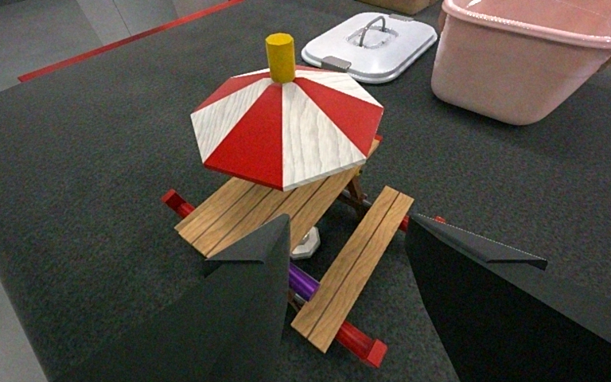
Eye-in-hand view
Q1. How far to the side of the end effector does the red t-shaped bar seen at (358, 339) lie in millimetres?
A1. The sideways correction needed to align the end effector with the red t-shaped bar seen at (358, 339) is 28 millimeters to the right.

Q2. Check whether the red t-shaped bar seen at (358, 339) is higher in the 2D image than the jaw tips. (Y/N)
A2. N.

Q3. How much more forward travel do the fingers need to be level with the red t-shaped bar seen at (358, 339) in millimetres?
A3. Projected onto the approach axis, the distance from the fingertips to the red t-shaped bar seen at (358, 339) comes to 73 millimeters.

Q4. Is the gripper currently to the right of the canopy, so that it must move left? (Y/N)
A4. Y.

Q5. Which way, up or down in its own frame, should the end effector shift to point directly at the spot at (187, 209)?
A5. To aim directly at the spot at (187, 209), the end effector must shift, in its own frame, down.

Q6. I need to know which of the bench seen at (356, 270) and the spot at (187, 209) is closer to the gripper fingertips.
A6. Between the bench seen at (356, 270) and the spot at (187, 209), the closer to the fingers is the bench seen at (356, 270).

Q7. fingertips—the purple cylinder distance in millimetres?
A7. Measured at the fingertips, my distance to the purple cylinder is 114 millimeters.

